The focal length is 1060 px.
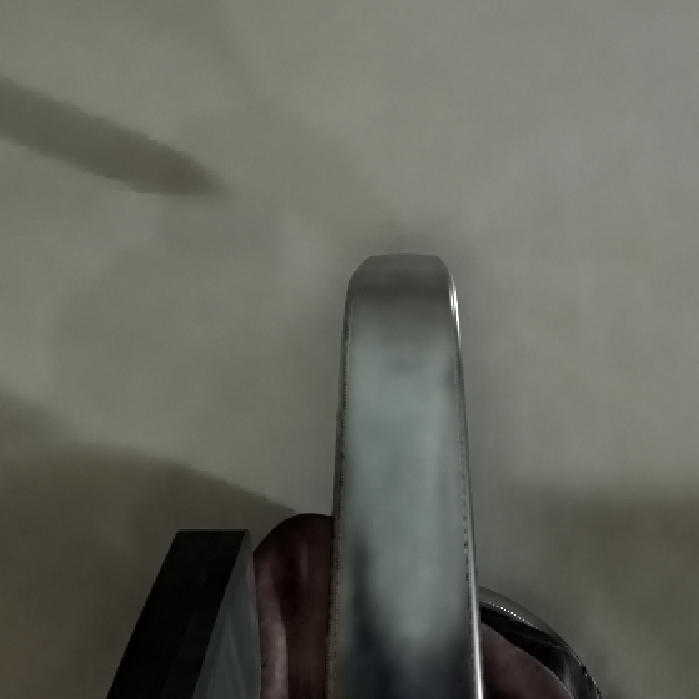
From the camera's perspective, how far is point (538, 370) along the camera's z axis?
24.5 centimetres

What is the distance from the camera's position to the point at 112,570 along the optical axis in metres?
0.247

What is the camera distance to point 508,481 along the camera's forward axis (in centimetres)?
24.3

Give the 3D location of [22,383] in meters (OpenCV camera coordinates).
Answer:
(-0.073, 0.006, 0.252)

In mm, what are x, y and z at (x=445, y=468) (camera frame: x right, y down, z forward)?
(17, 19, 184)

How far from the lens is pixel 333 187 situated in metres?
0.251

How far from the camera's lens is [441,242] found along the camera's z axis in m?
0.249

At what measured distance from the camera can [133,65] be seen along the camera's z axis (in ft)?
0.844

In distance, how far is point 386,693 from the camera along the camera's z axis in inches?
7.06

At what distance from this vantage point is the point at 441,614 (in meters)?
0.180

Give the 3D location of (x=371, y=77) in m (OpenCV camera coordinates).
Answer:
(0.005, -0.067, 0.253)

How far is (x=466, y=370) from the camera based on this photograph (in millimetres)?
246
